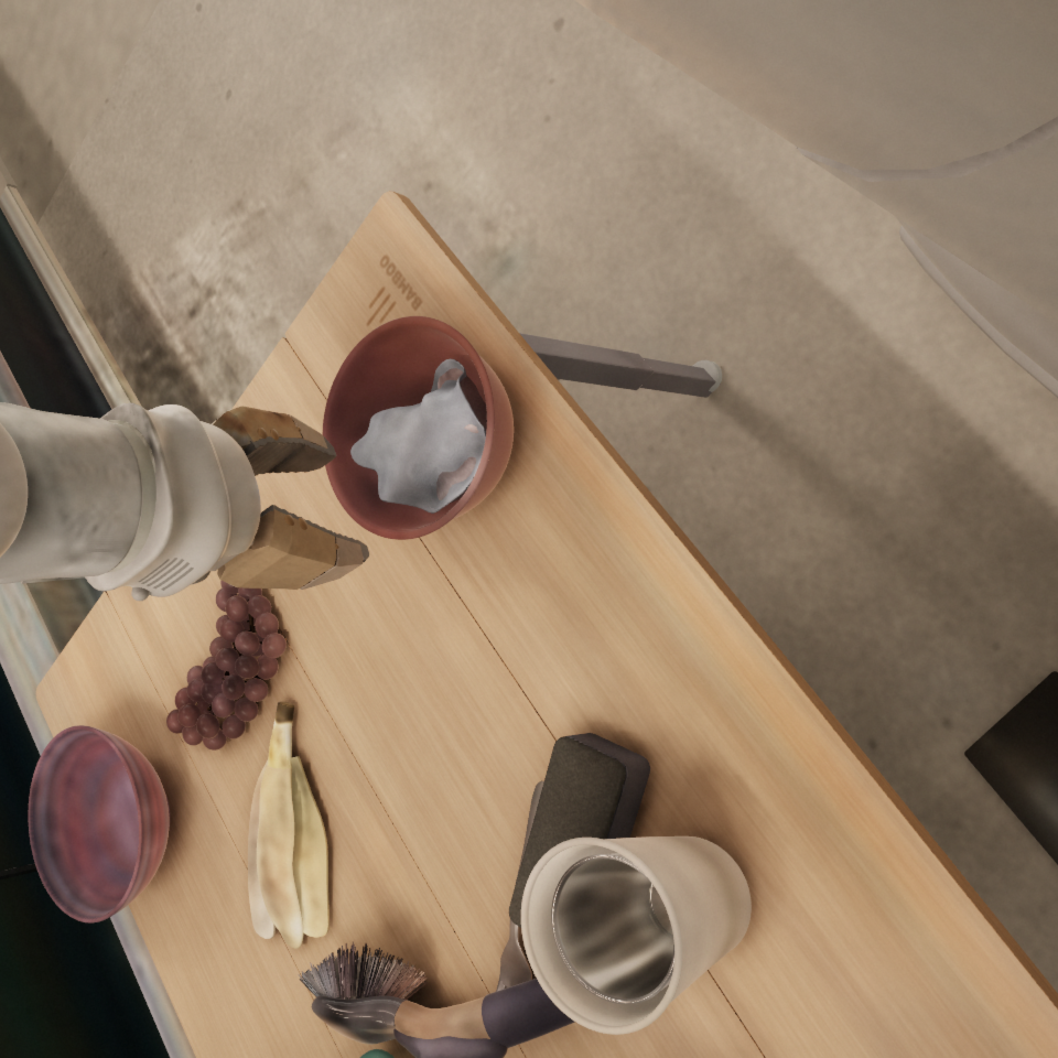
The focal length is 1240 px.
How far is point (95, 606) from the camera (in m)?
1.10
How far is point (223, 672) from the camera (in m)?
0.95
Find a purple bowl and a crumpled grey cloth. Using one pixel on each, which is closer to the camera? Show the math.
Purple bowl: at (107, 863), depth ≈ 103.9 cm
Crumpled grey cloth: at (425, 467), depth ≈ 77.2 cm
Depths: 77.2 < 103.9
Closer: crumpled grey cloth
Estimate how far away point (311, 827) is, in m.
0.90
